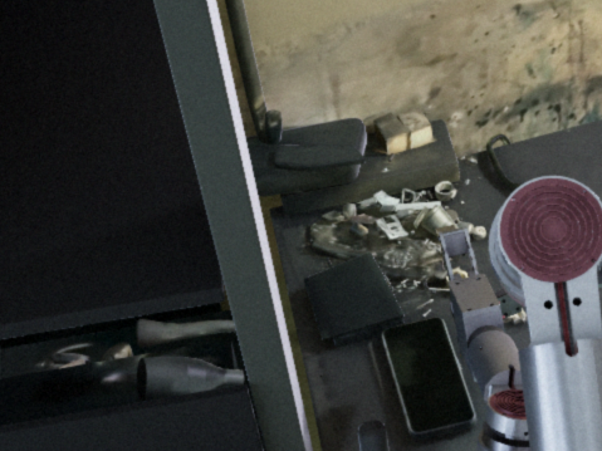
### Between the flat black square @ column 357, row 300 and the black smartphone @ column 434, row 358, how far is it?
~0.13 m.

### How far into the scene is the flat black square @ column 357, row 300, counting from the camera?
~1.97 m.

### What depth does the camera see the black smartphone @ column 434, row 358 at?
~1.90 m.

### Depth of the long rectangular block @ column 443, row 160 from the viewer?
~2.11 m.

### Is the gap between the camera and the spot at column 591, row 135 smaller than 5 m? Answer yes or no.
Yes.

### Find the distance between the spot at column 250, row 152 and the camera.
~2.11 m.

